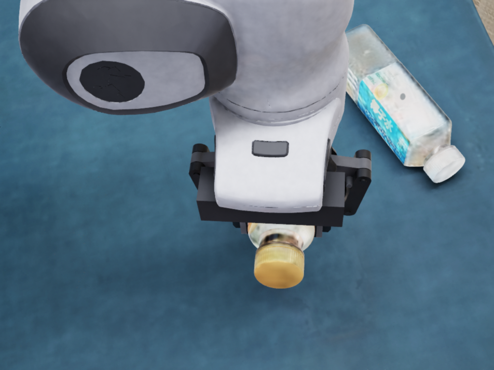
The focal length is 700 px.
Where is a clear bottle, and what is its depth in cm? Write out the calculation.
Position in the image: (406, 108)
Endpoints: (364, 115), (413, 76)
Apparent size = sqrt((413 - 364)**2 + (115 - 76)**2) = 63 px
Real size ~ 6.8 cm
Distance = focal length * real size / apparent size = 700 * 6.8 / 63 = 75.6 cm
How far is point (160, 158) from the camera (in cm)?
78.1
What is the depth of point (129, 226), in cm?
74.3
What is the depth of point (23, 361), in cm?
68.1
